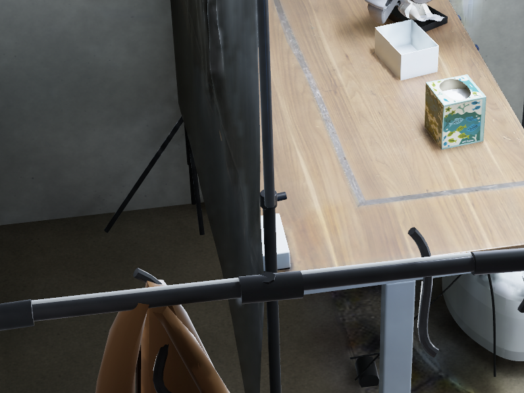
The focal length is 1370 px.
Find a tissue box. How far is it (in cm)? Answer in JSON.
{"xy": [462, 112], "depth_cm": 328.0}
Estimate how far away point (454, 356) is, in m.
3.999
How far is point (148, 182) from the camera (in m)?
4.513
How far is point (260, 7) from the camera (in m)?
2.421
